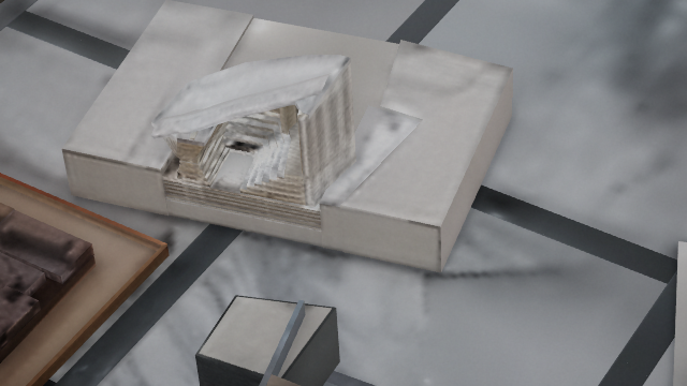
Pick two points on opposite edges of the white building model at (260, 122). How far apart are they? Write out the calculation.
Actual size ≈ 56.0 cm
Endpoints: (103, 89), (487, 170)
Size in pixels = √((487 − 103)² + (170 − 89)²) = 392 px
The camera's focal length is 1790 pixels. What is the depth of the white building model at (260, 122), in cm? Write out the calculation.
Depth = focal length × actual size / size in pixels = 1790 × 56.0 / 392 = 255.7 cm
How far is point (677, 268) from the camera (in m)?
2.355
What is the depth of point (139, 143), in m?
2.467
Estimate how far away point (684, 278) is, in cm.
234.2
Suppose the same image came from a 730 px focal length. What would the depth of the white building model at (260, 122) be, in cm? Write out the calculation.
Depth = focal length × actual size / size in pixels = 730 × 56.0 / 392 = 104.3 cm
